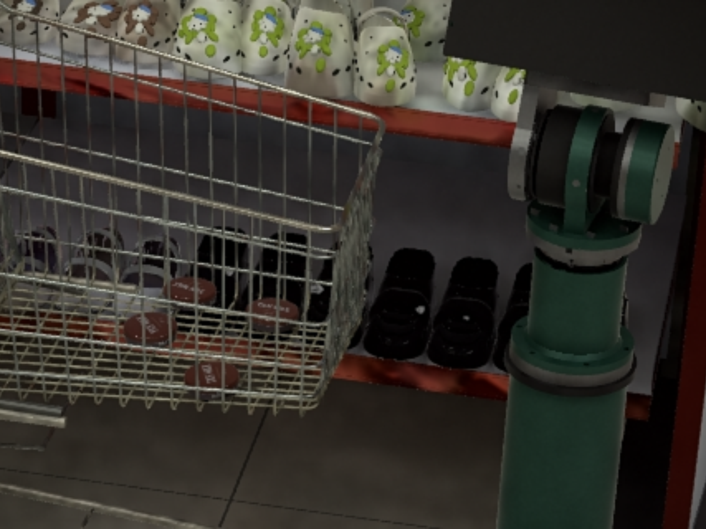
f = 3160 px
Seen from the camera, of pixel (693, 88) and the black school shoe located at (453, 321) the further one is the black school shoe located at (453, 321).
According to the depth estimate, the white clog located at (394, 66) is 3.92 m from the camera.
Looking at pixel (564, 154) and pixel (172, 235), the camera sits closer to pixel (564, 154).
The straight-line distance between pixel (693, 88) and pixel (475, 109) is 0.72 m.
